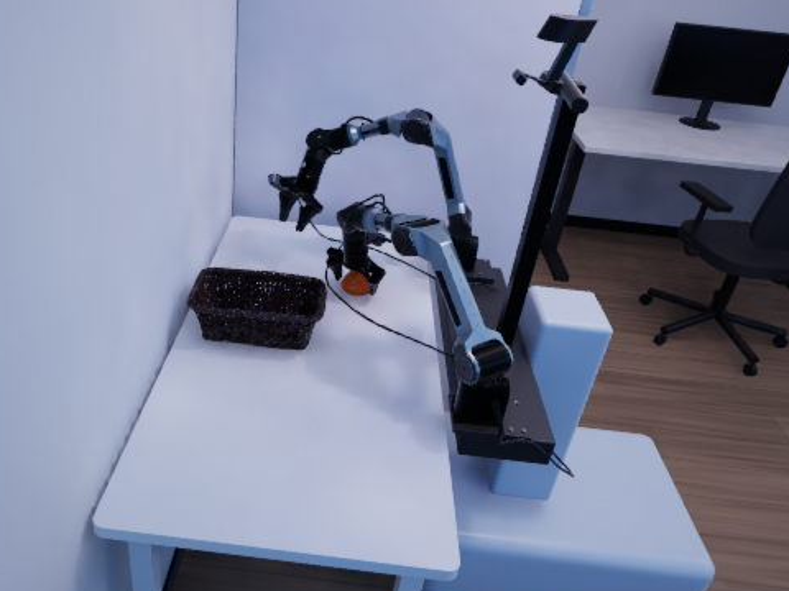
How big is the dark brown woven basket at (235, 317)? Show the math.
True span ≈ 29.7 cm
Opposite edges: (187, 299), (323, 315)
Span in pixels = √((323 - 187)² + (315 - 299)²) = 137 px
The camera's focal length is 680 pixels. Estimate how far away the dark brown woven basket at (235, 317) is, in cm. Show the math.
Depth = focal length · true span / span in pixels = 680 · 29.7 / 137 = 147.4 cm
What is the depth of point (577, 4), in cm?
176.1
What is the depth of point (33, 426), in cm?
85.4
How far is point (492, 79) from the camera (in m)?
1.871
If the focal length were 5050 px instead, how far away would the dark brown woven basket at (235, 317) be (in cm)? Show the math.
Depth = focal length · true span / span in pixels = 5050 · 29.7 / 137 = 1094.8 cm
